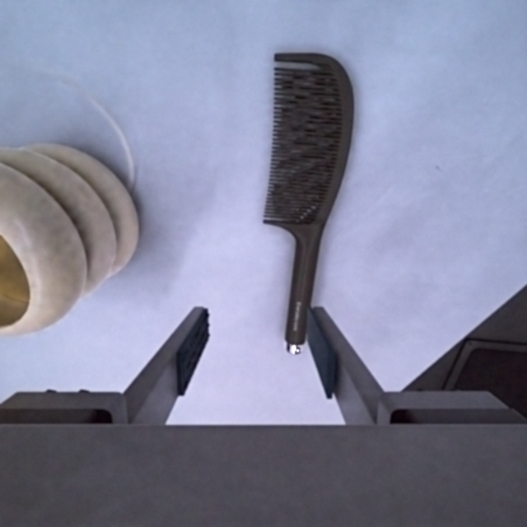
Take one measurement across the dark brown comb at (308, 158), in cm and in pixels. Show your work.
Physical span ≈ 21.3 cm
Opposite edges: (295, 353), (316, 52)
Span in the image = √((316 − 295)² + (353 − 52)²) = 302 px
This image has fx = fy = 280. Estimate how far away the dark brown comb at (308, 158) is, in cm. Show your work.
Depth = focal length × physical span / span in the image = 280 × 21.3 / 302 = 19.7 cm
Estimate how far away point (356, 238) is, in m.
0.219
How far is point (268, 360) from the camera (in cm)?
28.1
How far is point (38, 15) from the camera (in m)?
0.174
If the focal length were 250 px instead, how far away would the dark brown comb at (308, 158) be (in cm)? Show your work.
Depth = focal length × physical span / span in the image = 250 × 21.3 / 302 = 17.6 cm
